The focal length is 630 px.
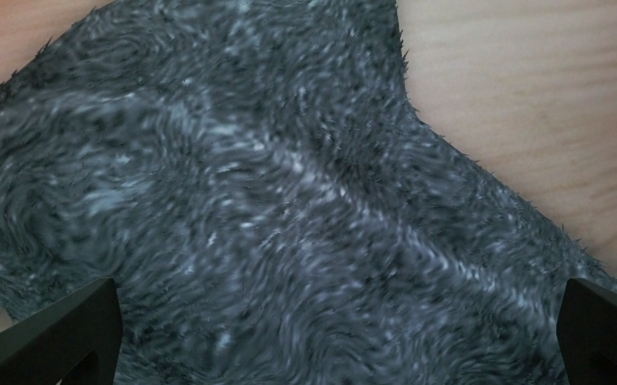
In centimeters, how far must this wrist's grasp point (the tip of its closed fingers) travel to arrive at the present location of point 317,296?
0.5

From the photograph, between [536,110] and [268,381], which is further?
[536,110]

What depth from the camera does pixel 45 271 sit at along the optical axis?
13.2 cm

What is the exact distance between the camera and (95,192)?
4.97 inches

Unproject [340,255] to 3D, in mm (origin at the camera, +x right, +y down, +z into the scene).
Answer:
(7, 13, 132)

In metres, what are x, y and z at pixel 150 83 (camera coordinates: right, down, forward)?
(-0.034, -0.024, 0.137)

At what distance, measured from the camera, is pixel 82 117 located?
0.441 feet

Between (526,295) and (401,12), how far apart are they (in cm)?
7.5

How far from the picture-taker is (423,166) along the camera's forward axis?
0.15m

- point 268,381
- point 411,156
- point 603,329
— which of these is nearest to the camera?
point 603,329

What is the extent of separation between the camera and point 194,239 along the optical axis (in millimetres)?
125

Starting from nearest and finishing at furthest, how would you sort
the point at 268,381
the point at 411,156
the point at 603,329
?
the point at 603,329, the point at 268,381, the point at 411,156

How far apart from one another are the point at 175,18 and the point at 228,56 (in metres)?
0.02

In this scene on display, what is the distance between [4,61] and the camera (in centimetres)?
15.7

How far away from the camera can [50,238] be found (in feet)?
0.42

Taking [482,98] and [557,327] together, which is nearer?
[557,327]

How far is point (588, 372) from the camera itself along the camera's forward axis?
11.4cm

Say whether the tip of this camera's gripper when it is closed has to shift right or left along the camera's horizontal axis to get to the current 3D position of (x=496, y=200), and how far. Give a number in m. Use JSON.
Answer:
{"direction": "right", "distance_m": 0.039}

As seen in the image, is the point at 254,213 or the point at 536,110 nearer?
the point at 254,213

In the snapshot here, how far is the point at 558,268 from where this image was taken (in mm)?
147

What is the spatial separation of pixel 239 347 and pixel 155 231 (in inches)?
1.14

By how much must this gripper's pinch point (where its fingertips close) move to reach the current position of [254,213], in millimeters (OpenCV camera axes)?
(-17, -18, 2)

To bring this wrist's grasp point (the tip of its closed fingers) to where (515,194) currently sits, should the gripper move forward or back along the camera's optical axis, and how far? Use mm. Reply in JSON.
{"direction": "forward", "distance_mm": 29}

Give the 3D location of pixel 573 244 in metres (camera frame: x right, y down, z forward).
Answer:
(0.064, 0.013, 0.153)

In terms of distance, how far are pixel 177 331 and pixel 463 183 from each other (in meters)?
0.07

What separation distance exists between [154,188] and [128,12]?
48mm
